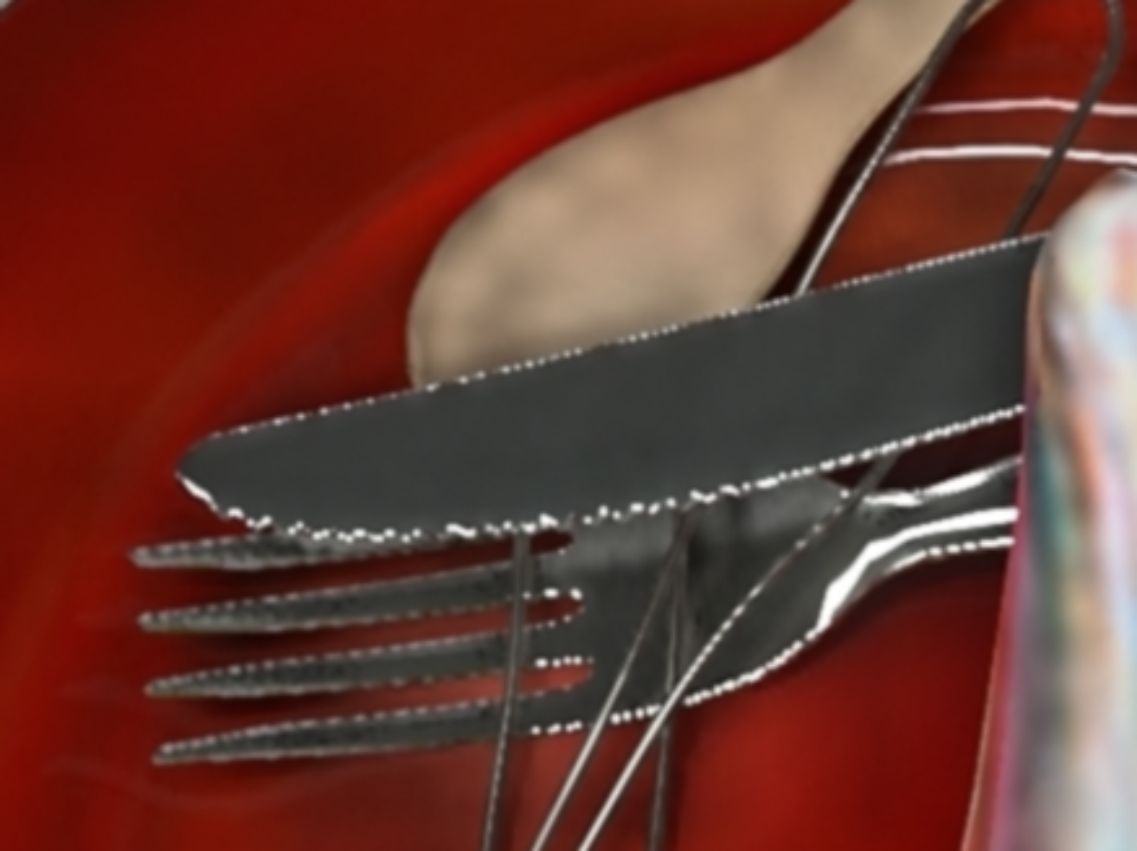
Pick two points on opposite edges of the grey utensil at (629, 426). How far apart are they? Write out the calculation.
True size ~ 1.7 cm
Endpoints: (609, 343), (651, 515)
Size in pixels = sqrt((651 - 609)**2 + (515 - 343)**2) = 177 px
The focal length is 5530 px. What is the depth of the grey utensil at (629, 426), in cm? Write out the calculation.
Distance from the camera = focal length * true size / size in pixels = 5530 * 1.7 / 177 = 53.1 cm
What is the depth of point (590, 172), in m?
0.524
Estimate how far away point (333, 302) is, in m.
0.524
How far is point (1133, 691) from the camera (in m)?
0.479
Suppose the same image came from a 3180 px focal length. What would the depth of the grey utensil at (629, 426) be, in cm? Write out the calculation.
Distance from the camera = focal length * true size / size in pixels = 3180 * 1.7 / 177 = 30.5 cm
